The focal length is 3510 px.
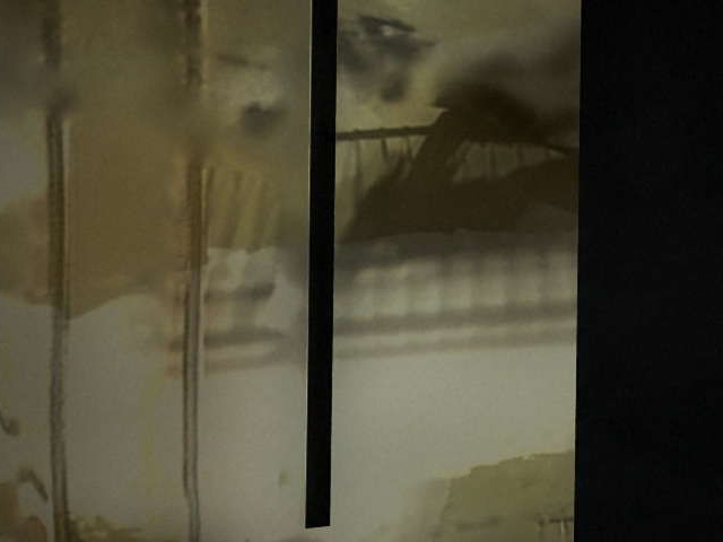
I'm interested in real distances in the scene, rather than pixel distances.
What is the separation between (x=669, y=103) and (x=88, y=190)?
524 mm

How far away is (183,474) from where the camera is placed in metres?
3.193

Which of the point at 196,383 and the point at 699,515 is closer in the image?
the point at 699,515

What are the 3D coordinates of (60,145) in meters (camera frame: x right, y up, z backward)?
(-0.264, 0.110, -3.075)

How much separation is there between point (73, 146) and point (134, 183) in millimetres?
67

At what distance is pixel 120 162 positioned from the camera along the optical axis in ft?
10.168

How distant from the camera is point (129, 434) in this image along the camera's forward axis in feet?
10.382

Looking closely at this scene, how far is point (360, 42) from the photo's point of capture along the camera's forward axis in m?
3.155

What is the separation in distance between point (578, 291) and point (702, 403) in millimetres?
250

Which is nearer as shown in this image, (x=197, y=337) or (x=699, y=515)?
(x=699, y=515)

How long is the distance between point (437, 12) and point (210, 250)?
298mm

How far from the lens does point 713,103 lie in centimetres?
287.6

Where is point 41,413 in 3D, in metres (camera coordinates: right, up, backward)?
(-0.286, -0.127, -3.128)

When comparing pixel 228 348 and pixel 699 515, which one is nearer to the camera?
pixel 699 515

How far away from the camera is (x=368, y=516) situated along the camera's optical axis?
3.272m

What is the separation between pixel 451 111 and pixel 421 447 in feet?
1.050

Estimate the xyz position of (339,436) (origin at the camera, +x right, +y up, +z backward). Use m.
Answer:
(-0.020, -0.153, -3.240)

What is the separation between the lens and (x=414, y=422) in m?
3.265

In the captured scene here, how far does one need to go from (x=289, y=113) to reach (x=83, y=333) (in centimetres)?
27.0

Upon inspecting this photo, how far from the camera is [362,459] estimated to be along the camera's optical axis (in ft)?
10.677

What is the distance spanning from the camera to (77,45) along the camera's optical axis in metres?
3.059
